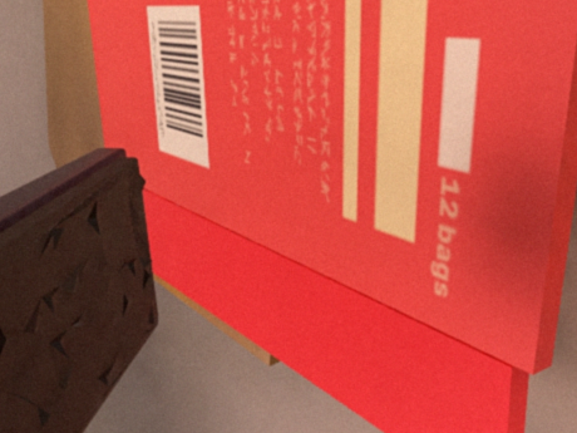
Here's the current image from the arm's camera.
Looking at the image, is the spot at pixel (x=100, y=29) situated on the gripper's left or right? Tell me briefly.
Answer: I'd say left.
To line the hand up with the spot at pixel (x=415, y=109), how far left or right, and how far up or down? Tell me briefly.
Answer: Approximately 4 millimetres right and 10 millimetres up.
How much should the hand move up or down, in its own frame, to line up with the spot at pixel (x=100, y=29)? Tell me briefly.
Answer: Go 18 millimetres up.
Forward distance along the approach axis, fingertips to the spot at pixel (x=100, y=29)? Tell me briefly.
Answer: The spot at pixel (x=100, y=29): 184 millimetres.
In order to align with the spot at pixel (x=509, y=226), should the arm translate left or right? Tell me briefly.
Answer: Right, I think.
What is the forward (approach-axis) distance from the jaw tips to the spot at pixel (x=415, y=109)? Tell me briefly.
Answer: Around 52 millimetres to go.
